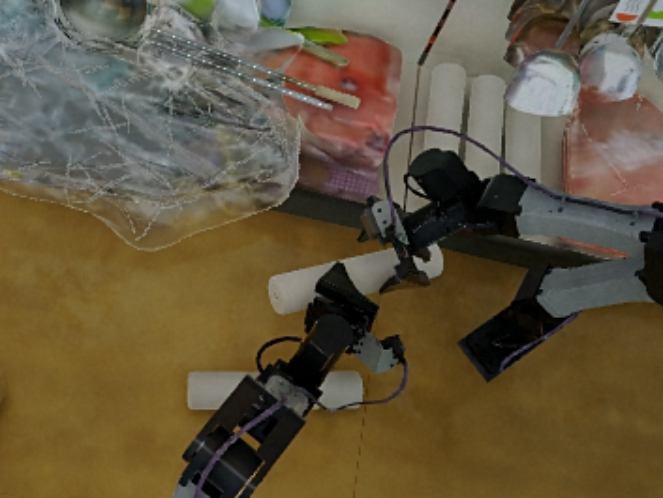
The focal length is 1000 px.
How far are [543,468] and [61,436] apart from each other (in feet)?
2.683

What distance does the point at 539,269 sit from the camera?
157.3 centimetres

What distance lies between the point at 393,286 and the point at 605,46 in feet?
1.521

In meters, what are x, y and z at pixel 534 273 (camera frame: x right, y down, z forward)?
(0.313, 0.037, 1.578)

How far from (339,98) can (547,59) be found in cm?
44.8

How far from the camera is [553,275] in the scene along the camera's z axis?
1.542 meters

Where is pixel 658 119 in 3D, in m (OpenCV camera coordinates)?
(0.610, -0.244, 1.918)

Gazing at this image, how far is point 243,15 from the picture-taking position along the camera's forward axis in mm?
1707

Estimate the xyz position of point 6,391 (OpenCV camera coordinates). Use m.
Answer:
(-0.529, 0.233, 1.597)

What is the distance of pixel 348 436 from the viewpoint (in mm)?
1699

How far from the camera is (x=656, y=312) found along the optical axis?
1939 mm

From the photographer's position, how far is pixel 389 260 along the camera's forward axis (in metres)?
1.604

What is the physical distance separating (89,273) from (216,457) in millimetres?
674

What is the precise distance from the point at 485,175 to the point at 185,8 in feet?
1.971

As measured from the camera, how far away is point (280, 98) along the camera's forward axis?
5.998 ft

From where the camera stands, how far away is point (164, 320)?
1709 millimetres

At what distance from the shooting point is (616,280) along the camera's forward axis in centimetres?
142.0

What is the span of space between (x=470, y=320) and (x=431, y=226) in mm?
403
